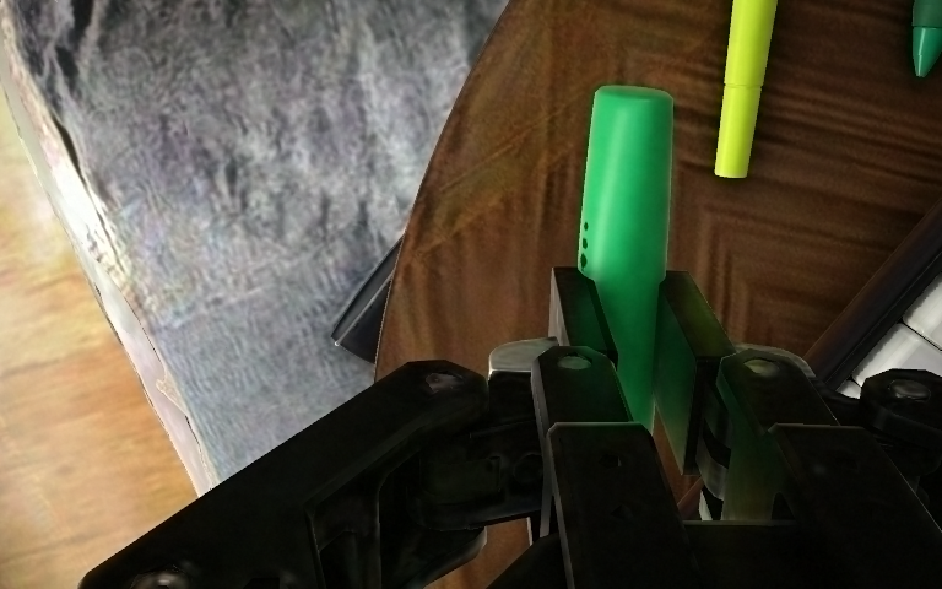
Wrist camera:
Relative to my fingertips, how far to the side is the lime highlighter at (753, 26)? Answer: 43 mm right
How far is the lime highlighter at (753, 26) from the tool's pointing line, up or down, in the wrist camera image? Answer: 46 mm up
